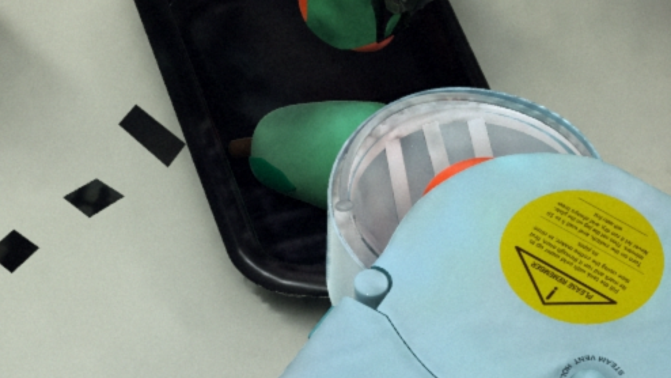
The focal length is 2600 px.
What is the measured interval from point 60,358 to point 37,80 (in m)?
0.17

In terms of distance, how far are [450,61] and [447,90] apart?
228mm

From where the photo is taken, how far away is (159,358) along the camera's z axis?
121.6cm

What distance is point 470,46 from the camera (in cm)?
131.0

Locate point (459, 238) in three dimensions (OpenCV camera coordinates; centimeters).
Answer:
(4.8, 1.9, 100.2)

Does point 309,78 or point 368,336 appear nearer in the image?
point 368,336

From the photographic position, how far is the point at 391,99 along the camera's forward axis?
1317 millimetres

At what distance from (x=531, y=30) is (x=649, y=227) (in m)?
0.36

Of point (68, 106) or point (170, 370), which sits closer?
point (170, 370)

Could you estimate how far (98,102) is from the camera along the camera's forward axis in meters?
1.31

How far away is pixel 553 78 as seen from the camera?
1.33m

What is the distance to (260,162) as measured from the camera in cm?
125.6

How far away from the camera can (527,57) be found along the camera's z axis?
134.3 cm

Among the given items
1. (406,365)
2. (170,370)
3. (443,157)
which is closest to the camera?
(406,365)

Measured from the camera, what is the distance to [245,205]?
4.173 feet

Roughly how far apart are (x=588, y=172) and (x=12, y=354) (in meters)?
0.33

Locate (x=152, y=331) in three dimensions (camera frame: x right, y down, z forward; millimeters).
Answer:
(-86, 67, 1226)
